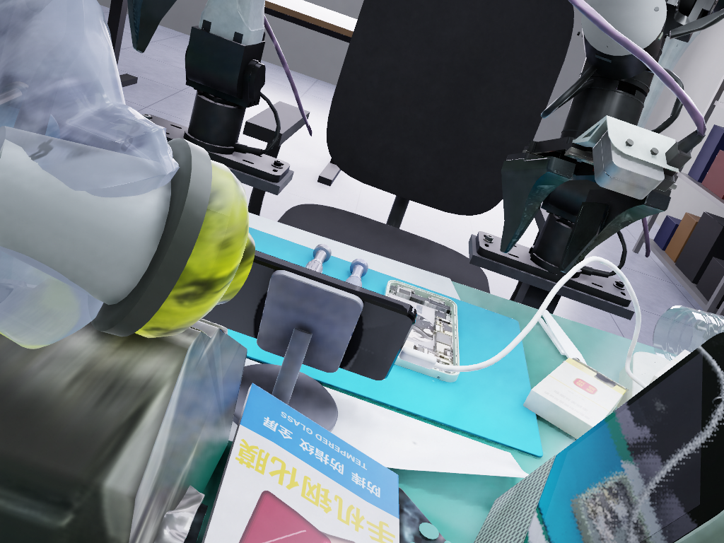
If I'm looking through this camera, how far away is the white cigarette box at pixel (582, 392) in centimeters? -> 56.9
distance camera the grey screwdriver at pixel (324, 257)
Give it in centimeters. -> 66.1
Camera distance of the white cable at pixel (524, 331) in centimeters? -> 44.9
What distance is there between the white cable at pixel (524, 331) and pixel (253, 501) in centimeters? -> 21.0
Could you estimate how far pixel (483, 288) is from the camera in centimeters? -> 149.2
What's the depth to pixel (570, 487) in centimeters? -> 33.5
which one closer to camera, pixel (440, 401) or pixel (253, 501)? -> pixel (253, 501)
